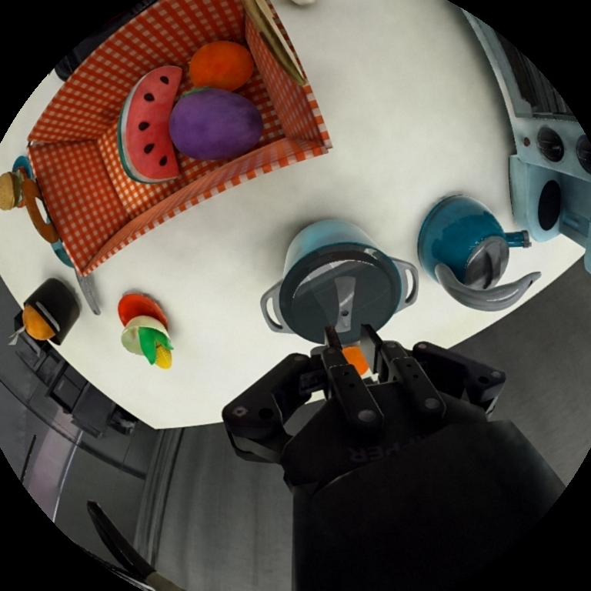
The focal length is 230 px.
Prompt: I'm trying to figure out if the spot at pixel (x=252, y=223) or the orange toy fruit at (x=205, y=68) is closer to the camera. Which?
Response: The orange toy fruit at (x=205, y=68).

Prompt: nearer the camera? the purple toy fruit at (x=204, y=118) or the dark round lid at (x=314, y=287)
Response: The purple toy fruit.

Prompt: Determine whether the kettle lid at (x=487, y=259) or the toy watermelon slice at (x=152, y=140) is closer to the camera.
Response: The toy watermelon slice.

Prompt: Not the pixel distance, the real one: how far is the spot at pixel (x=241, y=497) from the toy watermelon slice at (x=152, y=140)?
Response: Roughly 1280mm.

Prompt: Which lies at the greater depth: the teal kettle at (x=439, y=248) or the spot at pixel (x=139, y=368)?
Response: The spot at pixel (x=139, y=368).

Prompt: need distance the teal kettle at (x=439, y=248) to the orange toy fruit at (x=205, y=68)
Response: Roughly 286mm.

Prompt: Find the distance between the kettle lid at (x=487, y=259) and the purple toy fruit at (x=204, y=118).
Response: Roughly 288mm.

